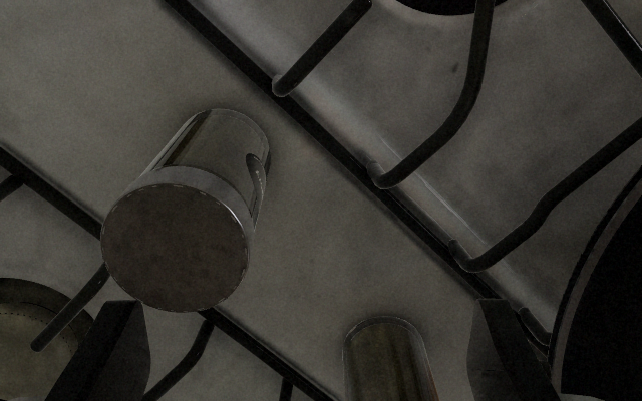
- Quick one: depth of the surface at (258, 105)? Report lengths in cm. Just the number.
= 23.9
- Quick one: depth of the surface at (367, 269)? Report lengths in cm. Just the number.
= 27.2
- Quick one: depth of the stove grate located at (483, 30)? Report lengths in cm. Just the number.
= 19.9
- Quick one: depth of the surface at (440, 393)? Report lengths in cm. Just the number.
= 30.4
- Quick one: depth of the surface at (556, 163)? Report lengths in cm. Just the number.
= 27.7
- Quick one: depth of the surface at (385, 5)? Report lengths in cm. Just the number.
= 24.3
